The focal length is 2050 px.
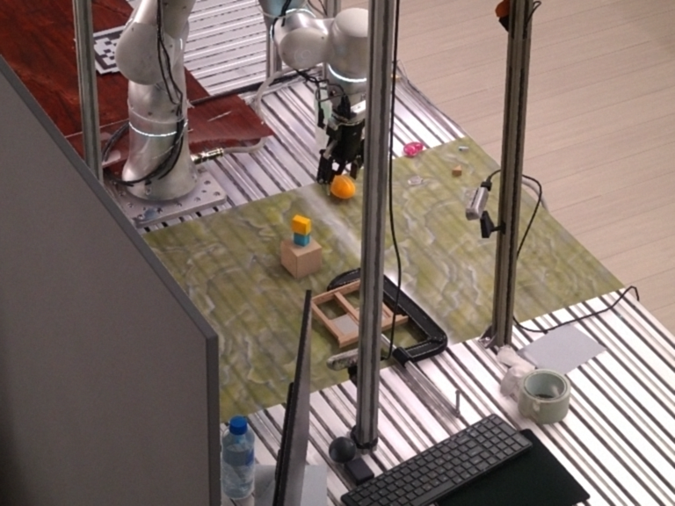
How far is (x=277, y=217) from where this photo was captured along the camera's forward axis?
14.347 feet

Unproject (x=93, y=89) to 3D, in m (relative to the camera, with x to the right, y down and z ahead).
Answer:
(-0.384, -0.258, 3.229)

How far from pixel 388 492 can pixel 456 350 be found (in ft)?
1.46

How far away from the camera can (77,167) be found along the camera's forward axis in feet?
10.17

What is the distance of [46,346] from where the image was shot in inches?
139.43

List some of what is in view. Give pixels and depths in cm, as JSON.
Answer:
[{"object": "note paper", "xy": [543, 353], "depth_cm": 403.9}, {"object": "wooden sliding window", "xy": [343, 323], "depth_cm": 407.8}, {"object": "black keyboard", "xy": [431, 482], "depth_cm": 372.0}, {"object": "crumpled tissue", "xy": [516, 368], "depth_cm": 396.1}, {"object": "computer screen", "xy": [294, 426], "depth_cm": 322.7}]

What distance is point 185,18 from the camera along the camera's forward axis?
406.3cm

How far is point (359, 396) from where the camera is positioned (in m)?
3.74

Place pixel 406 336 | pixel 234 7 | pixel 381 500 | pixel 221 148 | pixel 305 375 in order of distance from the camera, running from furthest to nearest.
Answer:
1. pixel 234 7
2. pixel 221 148
3. pixel 406 336
4. pixel 381 500
5. pixel 305 375

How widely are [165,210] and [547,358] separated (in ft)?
2.94

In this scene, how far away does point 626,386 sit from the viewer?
3972mm

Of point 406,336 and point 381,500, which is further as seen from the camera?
point 406,336

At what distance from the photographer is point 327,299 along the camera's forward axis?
413.6 cm

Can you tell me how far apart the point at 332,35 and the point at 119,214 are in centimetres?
123.2

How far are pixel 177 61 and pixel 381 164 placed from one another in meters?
0.93

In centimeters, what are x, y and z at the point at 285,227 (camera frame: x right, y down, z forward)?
(-11.1, -5.3, 434.4)

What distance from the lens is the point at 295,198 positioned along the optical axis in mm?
4428

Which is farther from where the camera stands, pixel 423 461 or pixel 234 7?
pixel 234 7
